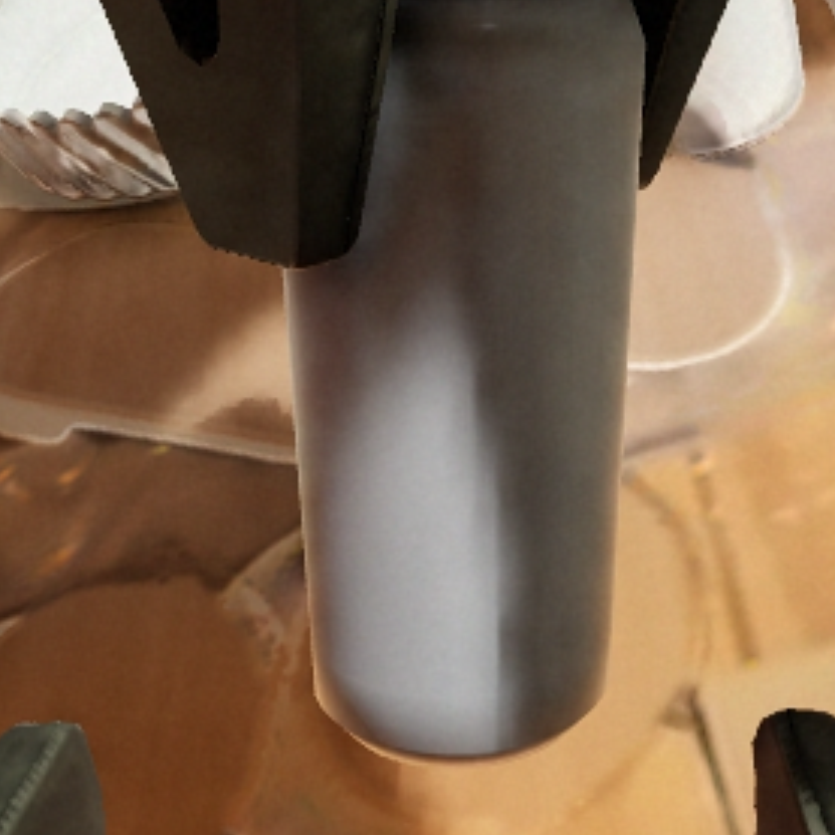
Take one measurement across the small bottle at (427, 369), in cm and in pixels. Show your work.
Physical span ~ 2.6 cm
Edge pixels: (289, 362), (626, 381)
Span in the image = sqrt((626 - 289)**2 + (381 - 362)**2) = 338 px
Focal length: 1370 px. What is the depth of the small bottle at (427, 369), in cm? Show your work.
Distance from the camera = focal length * physical span / span in the image = 1370 * 2.6 / 338 = 10.5 cm
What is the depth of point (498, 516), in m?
0.10
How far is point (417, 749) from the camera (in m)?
0.11
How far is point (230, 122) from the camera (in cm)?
9.6
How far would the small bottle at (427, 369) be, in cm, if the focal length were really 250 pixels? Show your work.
Distance from the camera = focal length * physical span / span in the image = 250 * 2.6 / 338 = 1.9 cm
